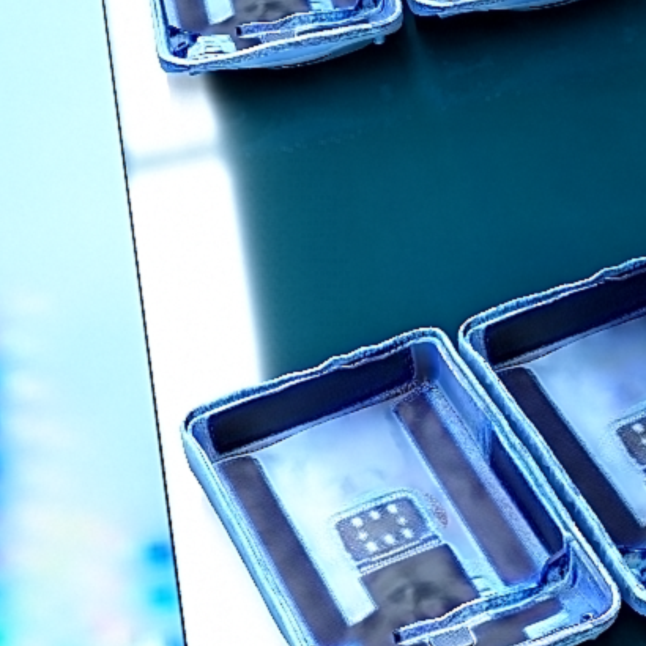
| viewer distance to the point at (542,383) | 63.7 cm. |
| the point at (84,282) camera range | 68.1 cm. |
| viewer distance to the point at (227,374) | 65.9 cm. |
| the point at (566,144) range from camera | 70.7 cm. |
